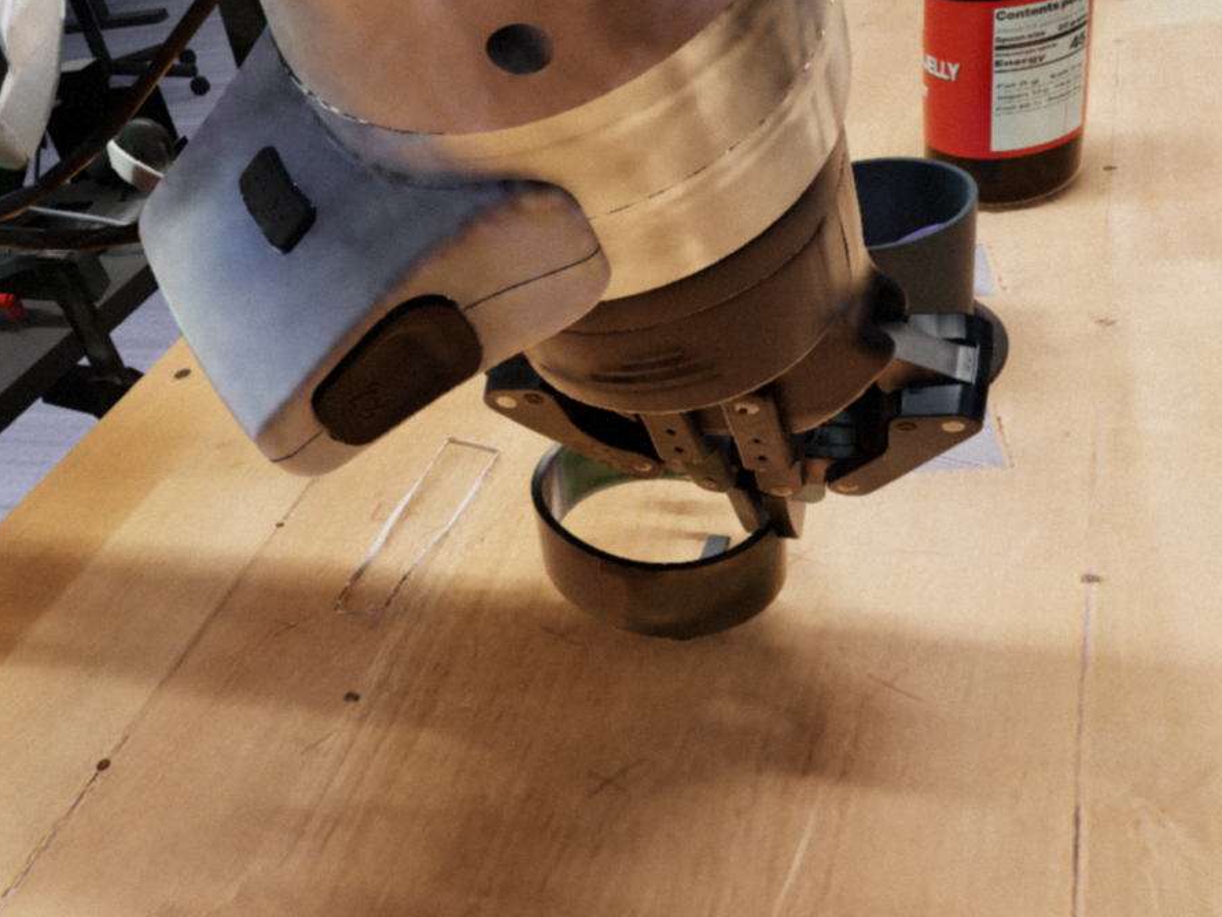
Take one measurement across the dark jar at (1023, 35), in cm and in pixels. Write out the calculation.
Real size ≈ 7.1 cm
Edges: (921, 35), (1092, 35)
Size in pixels = 1092 - 921 = 171 px
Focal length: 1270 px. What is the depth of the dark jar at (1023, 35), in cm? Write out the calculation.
Depth = focal length · real size / size in pixels = 1270 · 7.1 / 171 = 52.7 cm
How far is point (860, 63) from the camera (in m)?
0.764
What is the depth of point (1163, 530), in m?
0.409
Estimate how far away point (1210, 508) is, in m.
0.412
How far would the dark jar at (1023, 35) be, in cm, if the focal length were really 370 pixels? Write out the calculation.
Depth = focal length · real size / size in pixels = 370 · 7.1 / 171 = 15.4 cm
